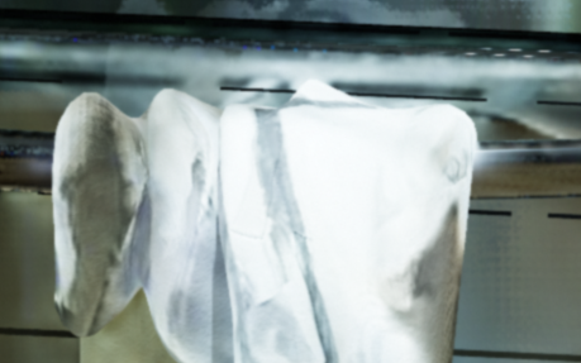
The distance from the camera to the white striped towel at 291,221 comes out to 0.660 meters.
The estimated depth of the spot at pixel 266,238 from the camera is 0.663 meters.
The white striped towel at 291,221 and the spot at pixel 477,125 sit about 0.143 meters from each other.
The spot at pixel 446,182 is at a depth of 0.671 meters.
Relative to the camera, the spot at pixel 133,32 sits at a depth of 0.760 meters.
